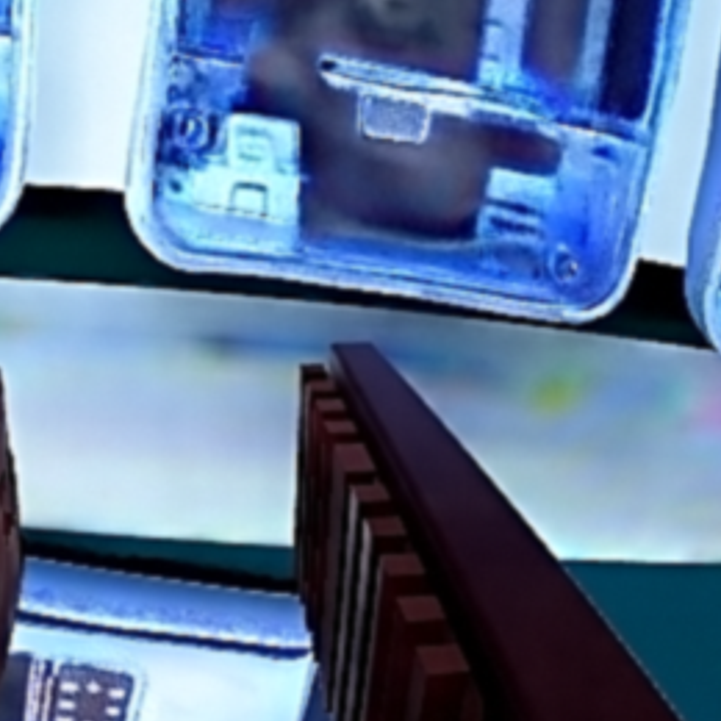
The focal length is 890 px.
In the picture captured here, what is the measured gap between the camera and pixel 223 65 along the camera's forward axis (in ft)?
0.345

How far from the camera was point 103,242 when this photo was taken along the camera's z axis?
0.118 meters

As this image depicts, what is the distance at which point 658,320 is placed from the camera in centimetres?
14.0

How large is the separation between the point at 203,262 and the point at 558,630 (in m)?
0.071

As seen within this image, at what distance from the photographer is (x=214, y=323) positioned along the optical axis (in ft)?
0.399

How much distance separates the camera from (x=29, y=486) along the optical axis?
0.406ft

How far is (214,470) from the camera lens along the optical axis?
0.423 feet

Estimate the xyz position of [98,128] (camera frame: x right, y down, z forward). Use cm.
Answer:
(-3.2, -3.0, 10.7)

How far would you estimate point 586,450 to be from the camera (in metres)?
0.141

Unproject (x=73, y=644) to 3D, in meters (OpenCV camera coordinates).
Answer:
(-0.047, 0.048, 0.138)

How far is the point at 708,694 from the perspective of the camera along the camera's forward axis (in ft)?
0.583

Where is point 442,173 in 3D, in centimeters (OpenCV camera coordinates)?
(1.1, -2.5, 11.6)

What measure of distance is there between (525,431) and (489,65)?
0.183ft

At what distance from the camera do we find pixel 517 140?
11.7 centimetres
